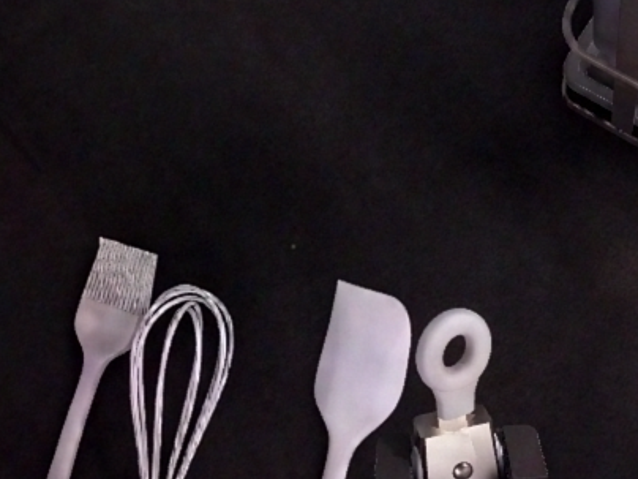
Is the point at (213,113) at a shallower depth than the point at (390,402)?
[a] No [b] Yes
a
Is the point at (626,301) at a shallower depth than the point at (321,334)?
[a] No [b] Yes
b
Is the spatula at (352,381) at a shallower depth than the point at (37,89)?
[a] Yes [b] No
a
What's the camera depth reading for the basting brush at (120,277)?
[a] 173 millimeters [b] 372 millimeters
b
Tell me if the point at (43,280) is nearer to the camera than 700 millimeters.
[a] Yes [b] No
a
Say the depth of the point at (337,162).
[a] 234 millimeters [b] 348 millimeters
b
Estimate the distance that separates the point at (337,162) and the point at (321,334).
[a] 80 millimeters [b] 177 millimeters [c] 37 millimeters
a
